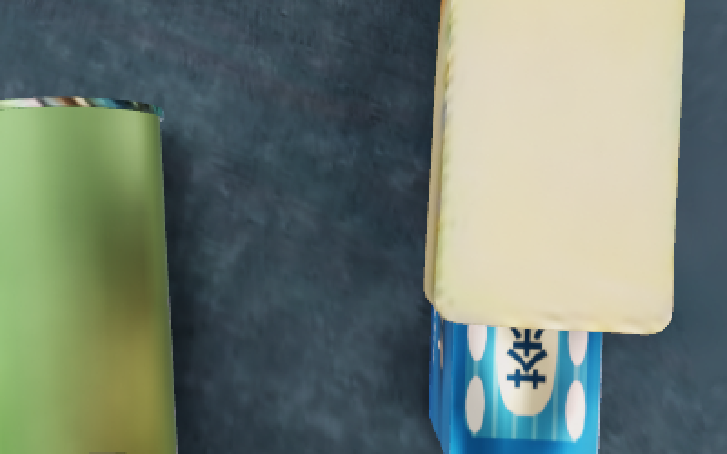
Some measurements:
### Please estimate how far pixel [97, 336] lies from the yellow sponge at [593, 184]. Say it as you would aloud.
Sixteen centimetres

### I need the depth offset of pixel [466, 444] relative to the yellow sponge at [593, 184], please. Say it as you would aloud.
Three centimetres

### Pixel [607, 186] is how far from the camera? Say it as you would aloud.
Eighteen centimetres

